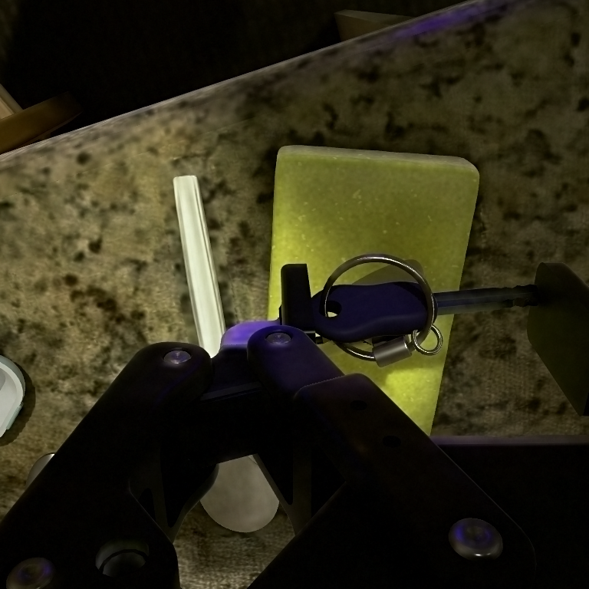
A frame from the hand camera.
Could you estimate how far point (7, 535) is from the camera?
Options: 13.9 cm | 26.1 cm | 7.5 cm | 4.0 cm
7.5 cm
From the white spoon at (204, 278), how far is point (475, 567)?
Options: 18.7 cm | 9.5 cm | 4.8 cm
18.7 cm
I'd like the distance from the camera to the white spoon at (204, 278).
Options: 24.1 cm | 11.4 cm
24.1 cm
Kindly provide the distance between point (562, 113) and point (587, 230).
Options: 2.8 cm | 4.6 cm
4.6 cm
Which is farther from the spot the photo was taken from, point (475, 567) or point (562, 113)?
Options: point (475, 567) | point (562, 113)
point (562, 113)
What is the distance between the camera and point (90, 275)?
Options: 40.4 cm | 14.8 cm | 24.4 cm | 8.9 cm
24.4 cm
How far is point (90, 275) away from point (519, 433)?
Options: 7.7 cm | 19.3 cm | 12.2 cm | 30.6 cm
19.3 cm
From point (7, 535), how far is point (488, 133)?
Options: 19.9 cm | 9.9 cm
19.9 cm
